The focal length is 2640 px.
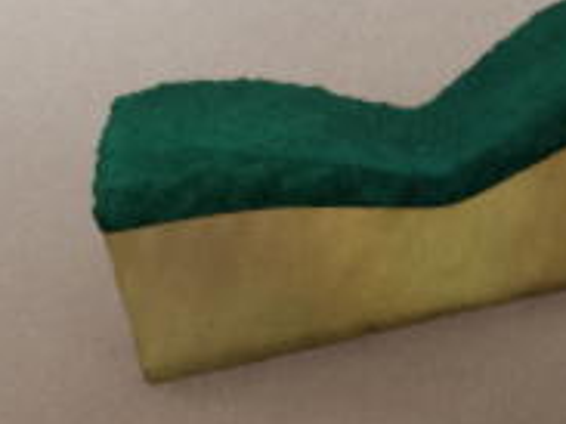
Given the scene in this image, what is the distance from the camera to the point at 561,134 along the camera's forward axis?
1.282 ft

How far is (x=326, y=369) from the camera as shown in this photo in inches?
15.21

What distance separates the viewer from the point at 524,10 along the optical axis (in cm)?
59.4

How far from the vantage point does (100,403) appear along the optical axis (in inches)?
15.56

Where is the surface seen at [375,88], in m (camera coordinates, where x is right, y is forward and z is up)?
(0.019, 0.554, 0.026)

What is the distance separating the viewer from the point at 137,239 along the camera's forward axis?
39.0cm

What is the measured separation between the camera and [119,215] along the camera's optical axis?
1.275 feet

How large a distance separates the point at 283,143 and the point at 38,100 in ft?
0.754

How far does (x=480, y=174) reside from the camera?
0.396 metres

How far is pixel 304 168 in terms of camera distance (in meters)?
0.393

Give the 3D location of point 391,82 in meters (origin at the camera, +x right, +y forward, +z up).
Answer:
(0.023, 0.557, 0.027)

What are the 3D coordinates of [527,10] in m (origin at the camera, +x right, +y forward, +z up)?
(0.055, 0.593, 0.045)

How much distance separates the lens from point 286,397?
37.9 cm
